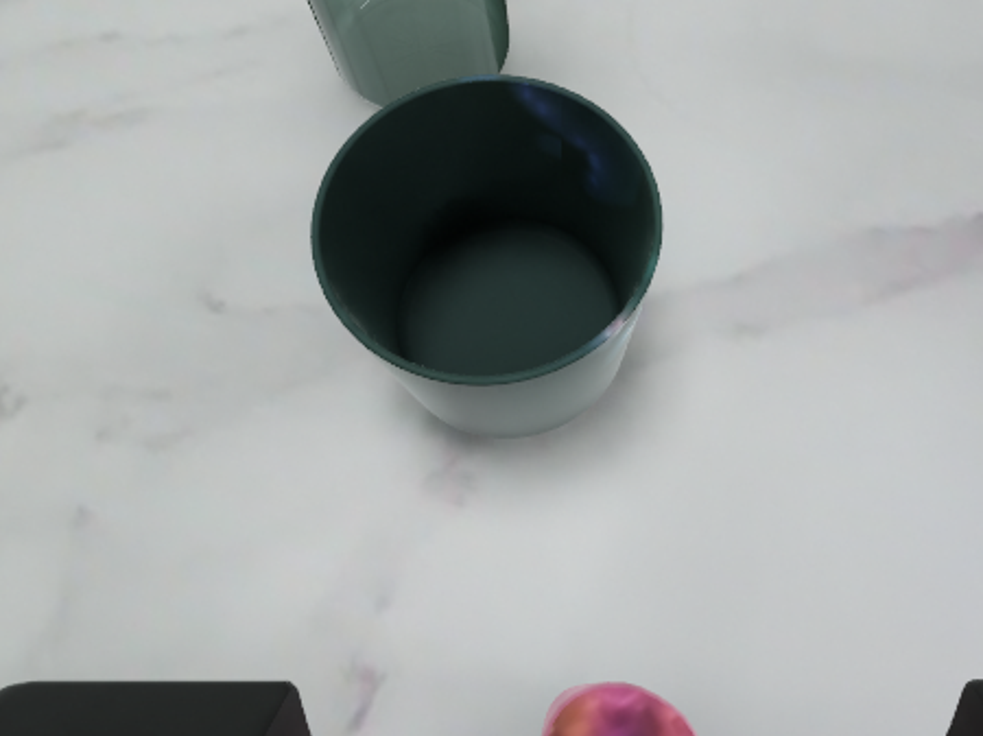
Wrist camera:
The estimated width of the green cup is 10.1 centimeters.
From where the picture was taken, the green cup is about 26.8 centimeters away.
